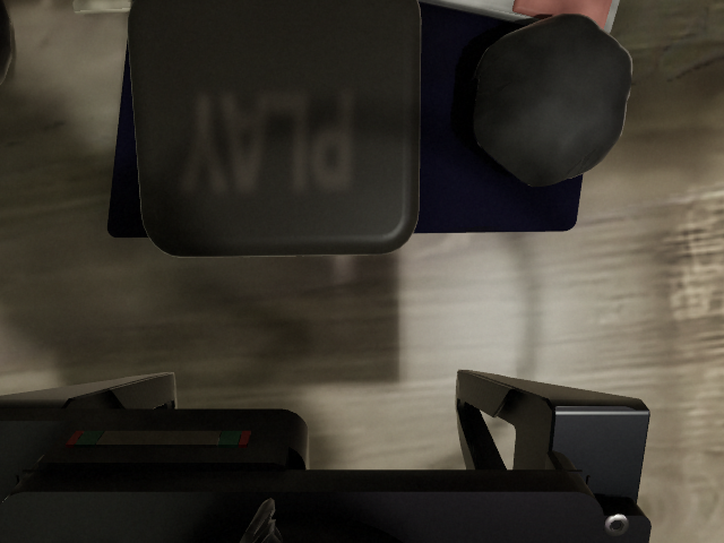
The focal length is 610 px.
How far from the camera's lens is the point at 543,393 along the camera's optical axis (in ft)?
0.461

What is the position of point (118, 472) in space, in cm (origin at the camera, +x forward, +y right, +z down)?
(10.4, -4.2, 3.5)

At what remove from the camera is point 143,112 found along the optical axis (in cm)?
17.7

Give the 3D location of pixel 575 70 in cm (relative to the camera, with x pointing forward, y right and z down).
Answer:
(18.3, 6.3, -6.0)

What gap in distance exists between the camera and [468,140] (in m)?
0.211

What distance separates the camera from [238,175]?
0.592ft

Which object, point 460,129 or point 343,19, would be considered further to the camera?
point 460,129

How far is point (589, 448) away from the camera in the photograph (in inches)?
5.12

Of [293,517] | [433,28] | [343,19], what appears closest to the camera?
[293,517]

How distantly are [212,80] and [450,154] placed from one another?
0.274 ft

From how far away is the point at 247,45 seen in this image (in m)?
0.176

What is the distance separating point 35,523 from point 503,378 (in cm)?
11.9

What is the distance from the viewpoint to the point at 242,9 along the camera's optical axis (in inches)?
6.87

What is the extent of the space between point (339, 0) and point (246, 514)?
0.141 metres

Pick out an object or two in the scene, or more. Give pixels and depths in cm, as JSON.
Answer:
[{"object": "dark rounded disc", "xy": [542, 114], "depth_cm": 18.5}]

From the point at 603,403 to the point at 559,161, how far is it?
0.086 meters

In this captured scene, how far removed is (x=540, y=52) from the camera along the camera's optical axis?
0.183 meters

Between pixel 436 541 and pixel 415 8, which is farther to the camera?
pixel 415 8
